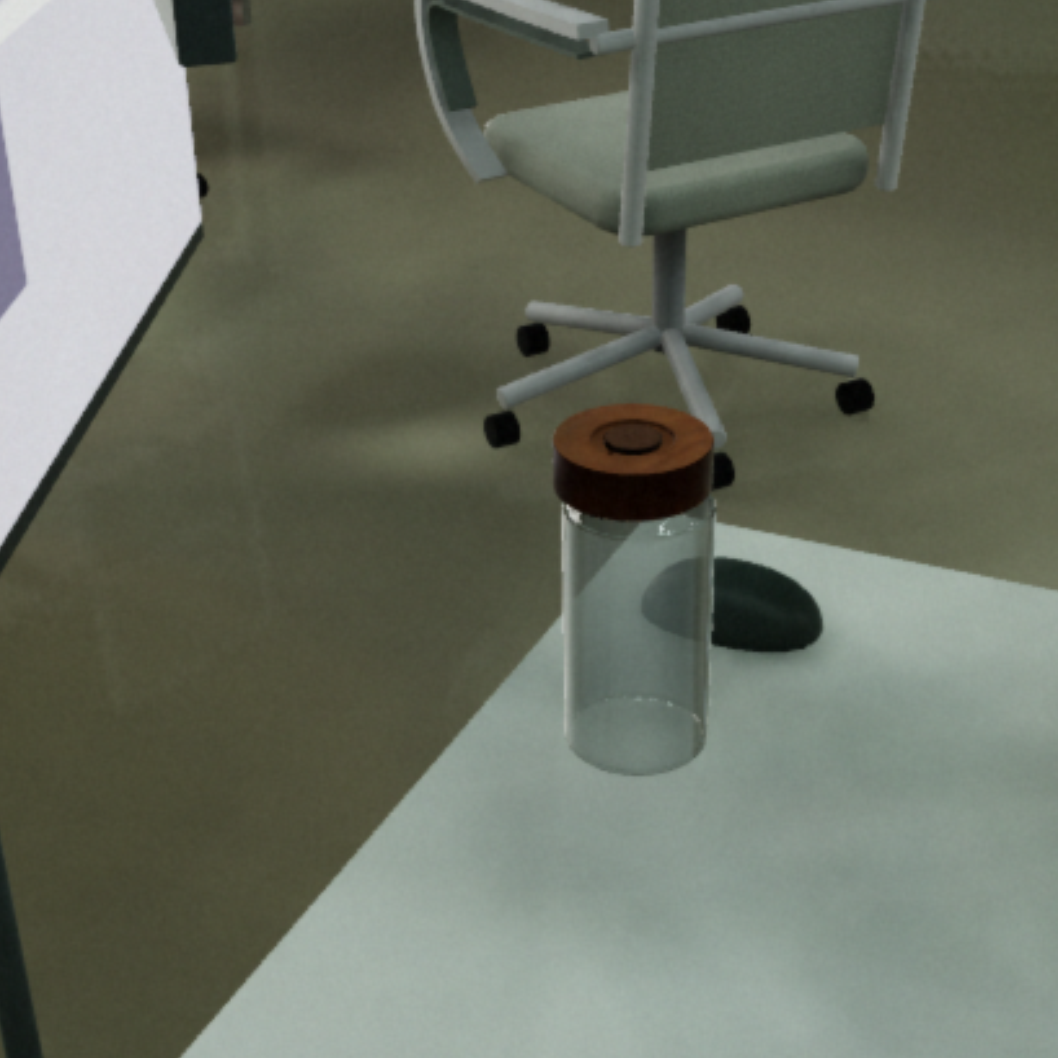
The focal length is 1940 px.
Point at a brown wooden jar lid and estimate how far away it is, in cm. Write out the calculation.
Position in the image: (591, 459)
Edges: (554, 463), (713, 463)
Size in the image = 713 - 554 = 159 px
Actual size: about 7.7 cm
Depth = focal length * actual size / size in the image = 1940 * 7.7 / 159 = 93.9 cm
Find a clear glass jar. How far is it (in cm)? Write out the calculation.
Position in the image: (614, 565)
Edges: (564, 635), (710, 635)
Size in the image = 710 - 564 = 146 px
Actual size: about 7.4 cm
Depth = focal length * actual size / size in the image = 1940 * 7.4 / 146 = 98.3 cm
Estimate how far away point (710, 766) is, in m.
1.019
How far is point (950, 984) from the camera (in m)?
0.873
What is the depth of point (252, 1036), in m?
0.852
